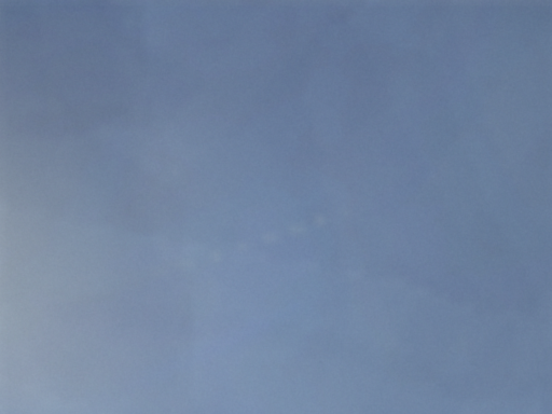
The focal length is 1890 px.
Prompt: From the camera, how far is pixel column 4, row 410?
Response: 32.3 centimeters

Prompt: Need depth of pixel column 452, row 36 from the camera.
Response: 33.9 centimeters

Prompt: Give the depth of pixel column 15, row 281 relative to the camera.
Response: 33.4 centimeters

